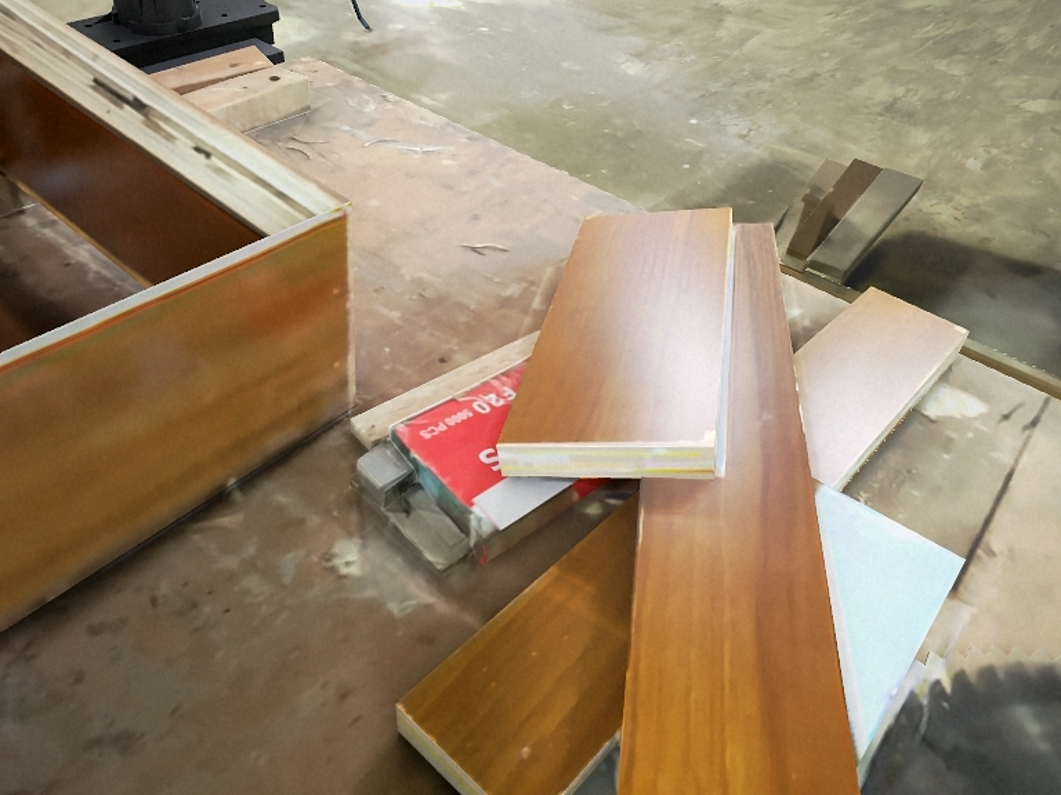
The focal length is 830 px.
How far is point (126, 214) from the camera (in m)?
0.409
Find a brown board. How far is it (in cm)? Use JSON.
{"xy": [641, 406], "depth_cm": 34.9}
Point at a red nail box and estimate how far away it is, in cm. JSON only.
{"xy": [449, 438], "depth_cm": 36.9}
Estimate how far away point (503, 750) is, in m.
0.270
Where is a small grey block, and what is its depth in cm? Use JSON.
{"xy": [387, 474], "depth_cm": 35.7}
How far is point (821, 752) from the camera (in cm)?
23.2
